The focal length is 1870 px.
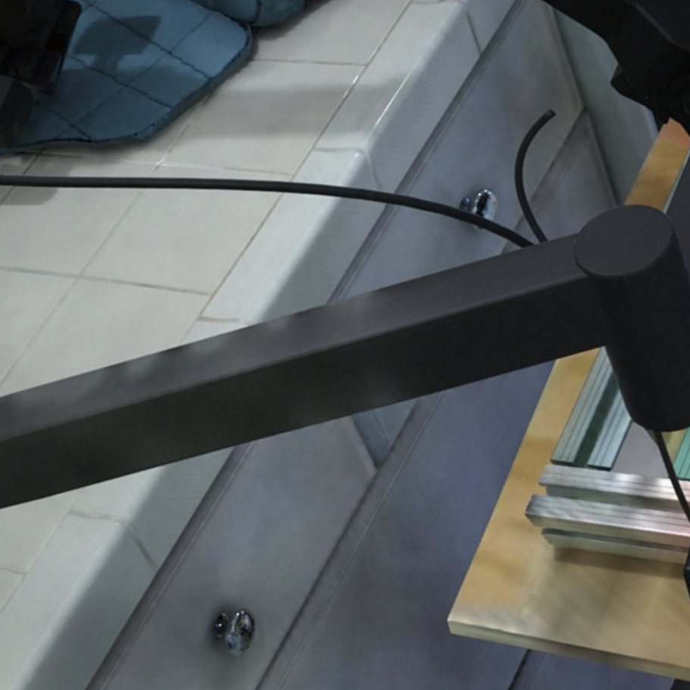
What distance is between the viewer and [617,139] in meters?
1.530

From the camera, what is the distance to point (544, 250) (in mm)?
467

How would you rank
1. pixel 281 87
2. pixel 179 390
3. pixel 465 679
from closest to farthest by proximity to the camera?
pixel 179 390
pixel 281 87
pixel 465 679

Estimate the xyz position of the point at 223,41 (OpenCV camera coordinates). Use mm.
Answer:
(-88, -220, 1359)

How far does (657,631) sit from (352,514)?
1.068 feet

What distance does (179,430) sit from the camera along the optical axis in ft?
1.612

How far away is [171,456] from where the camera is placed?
49.8cm

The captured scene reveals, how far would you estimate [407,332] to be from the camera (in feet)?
1.535

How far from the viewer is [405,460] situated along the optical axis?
1334mm

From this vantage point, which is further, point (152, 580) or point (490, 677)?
point (490, 677)

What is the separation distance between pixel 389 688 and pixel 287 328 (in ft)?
2.982

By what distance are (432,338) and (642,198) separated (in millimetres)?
826

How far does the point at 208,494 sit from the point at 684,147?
0.416 meters

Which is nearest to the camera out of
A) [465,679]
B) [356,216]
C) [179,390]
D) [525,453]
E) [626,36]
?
[179,390]

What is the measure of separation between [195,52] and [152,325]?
0.275 metres

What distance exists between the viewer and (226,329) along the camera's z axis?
3.769 feet

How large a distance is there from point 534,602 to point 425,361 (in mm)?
610

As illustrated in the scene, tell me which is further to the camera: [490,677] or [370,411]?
[490,677]

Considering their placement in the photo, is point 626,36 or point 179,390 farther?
point 626,36

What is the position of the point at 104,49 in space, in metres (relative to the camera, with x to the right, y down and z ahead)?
(-0.181, -0.223, 1.412)

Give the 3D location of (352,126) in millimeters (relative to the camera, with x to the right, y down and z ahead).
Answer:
(5, -146, 1253)

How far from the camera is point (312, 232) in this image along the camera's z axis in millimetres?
1189

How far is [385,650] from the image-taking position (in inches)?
52.86
